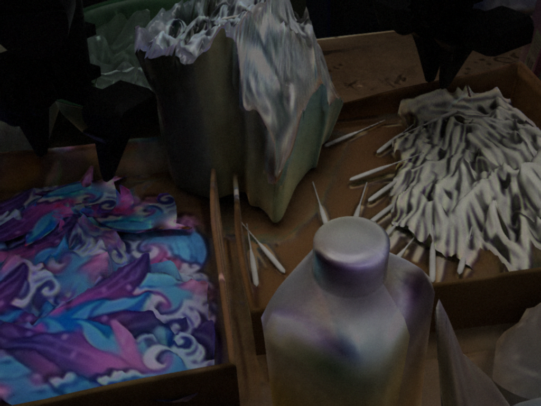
what depth is the spot at x=55, y=18 at
Answer: around 522mm
how far is it the spot at x=388, y=154 to the spot at x=328, y=285
Answer: around 454mm
Is the spot at x=505, y=16 less than 500mm from the camera?
Answer: no
